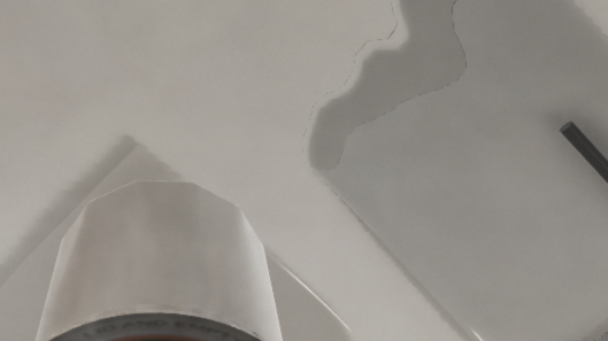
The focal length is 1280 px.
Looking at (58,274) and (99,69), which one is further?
(99,69)

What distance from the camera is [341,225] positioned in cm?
34.6

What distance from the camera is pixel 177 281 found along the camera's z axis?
195mm

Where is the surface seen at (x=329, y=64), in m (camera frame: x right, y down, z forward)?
(0.006, -0.027, 0.328)

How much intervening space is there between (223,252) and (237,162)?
132 millimetres

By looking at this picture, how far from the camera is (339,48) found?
32.7 cm

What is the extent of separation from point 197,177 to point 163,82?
2.8 centimetres

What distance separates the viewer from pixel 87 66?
0.33m

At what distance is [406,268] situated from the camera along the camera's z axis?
351mm

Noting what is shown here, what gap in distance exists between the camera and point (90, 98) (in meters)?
0.33

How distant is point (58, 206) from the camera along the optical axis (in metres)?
0.34

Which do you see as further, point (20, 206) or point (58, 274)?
point (20, 206)

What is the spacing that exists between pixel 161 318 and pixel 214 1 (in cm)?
15.4

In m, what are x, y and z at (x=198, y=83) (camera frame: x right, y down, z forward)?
(-0.027, -0.023, 0.330)

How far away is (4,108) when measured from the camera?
1.094ft

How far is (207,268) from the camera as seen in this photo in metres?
0.20

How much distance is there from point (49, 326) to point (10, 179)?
15.2cm

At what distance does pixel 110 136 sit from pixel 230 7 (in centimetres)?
4.7

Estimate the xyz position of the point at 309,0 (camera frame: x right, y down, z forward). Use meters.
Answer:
(0.001, -0.042, 0.322)

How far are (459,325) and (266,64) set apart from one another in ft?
0.30
